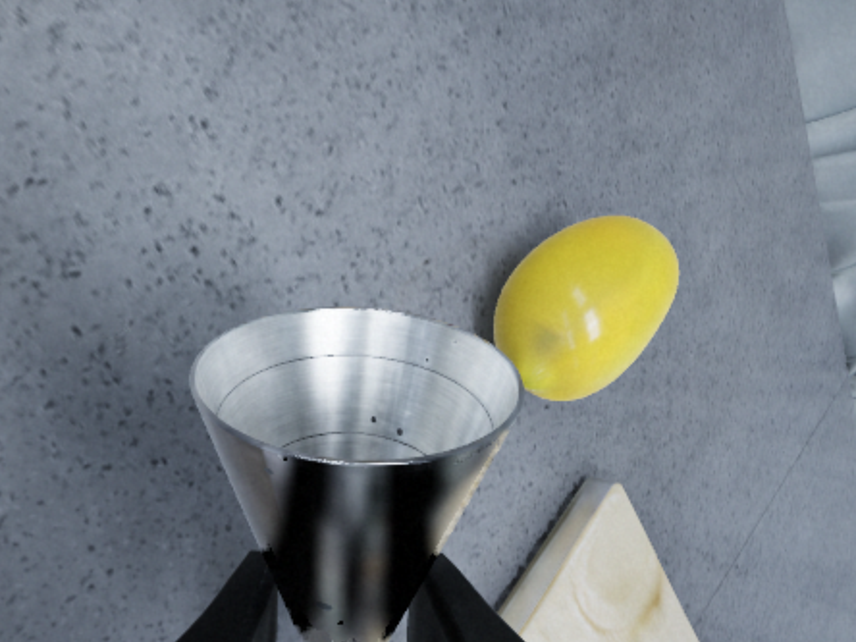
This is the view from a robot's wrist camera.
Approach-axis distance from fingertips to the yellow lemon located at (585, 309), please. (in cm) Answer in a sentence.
The gripper's remaining advance to be level with the yellow lemon located at (585, 309) is 10.2 cm.

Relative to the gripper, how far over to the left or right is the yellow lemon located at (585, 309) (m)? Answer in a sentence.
In the left-right direction, the yellow lemon located at (585, 309) is displaced from the claw by 0.083 m right.

